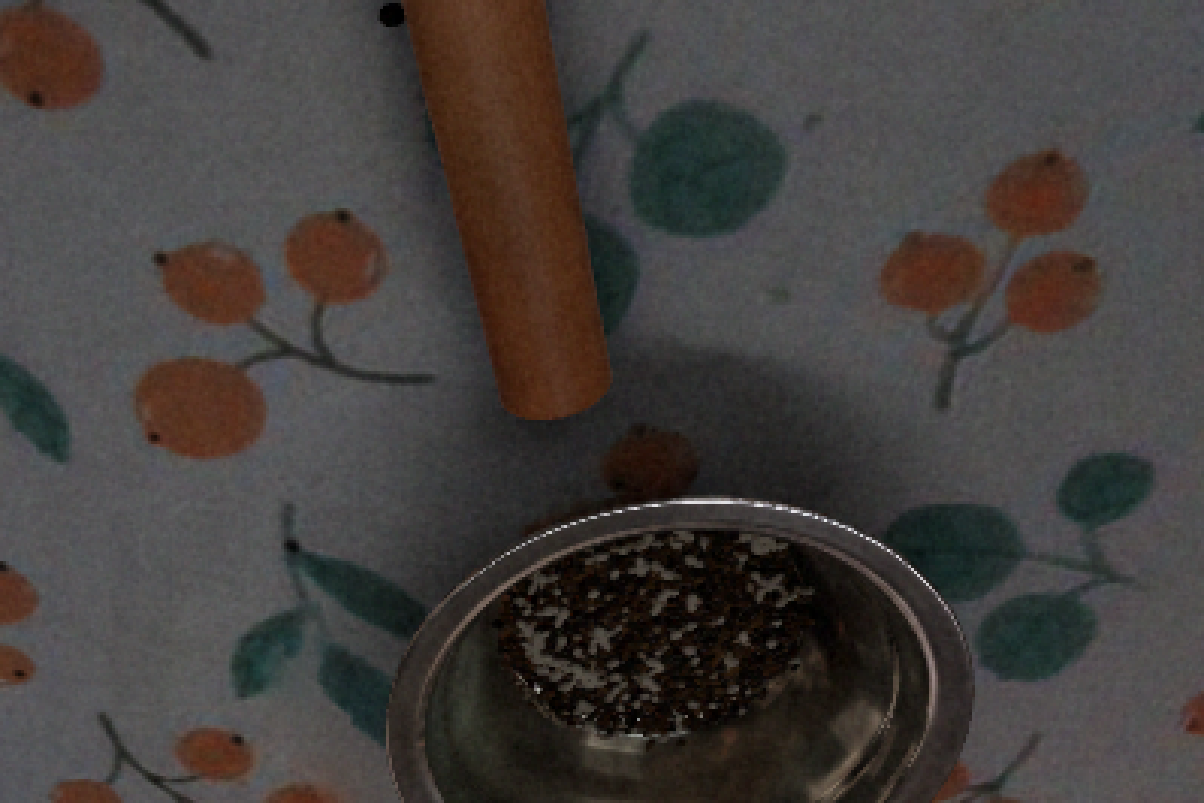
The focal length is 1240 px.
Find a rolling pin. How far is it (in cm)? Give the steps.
Pixel: (538, 291)
Edges: (444, 167), (569, 137)
Size in pixels = sqrt((569 - 444)**2 + (167 - 137)**2) = 129 px
Actual size ~ 2.5 cm
Depth = focal length * actual size / size in pixels = 1240 * 2.5 / 129 = 24.0 cm
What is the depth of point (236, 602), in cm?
32.2
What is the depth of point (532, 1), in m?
0.22
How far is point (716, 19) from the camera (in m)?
0.25
